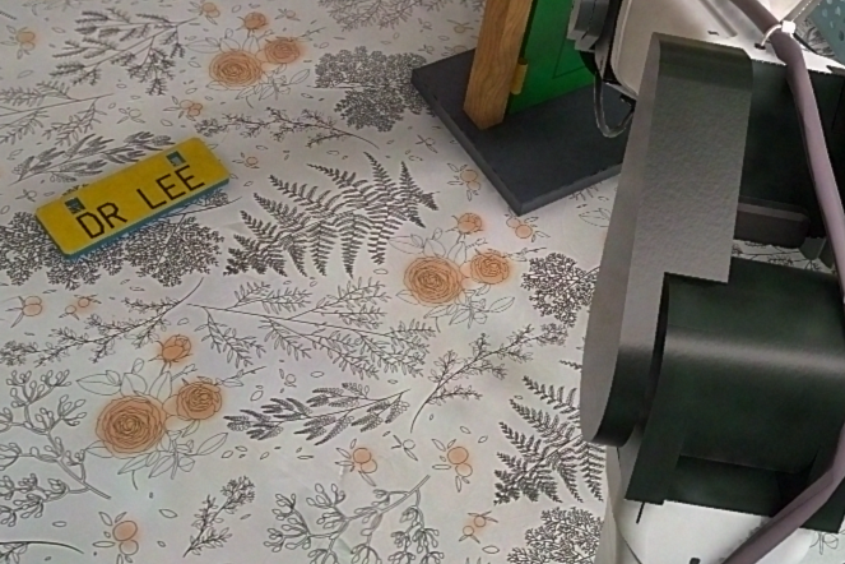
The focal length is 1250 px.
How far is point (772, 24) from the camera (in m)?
0.420
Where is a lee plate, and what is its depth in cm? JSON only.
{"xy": [112, 218], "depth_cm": 82.8}
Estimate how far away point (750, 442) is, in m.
0.362
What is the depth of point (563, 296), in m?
0.853
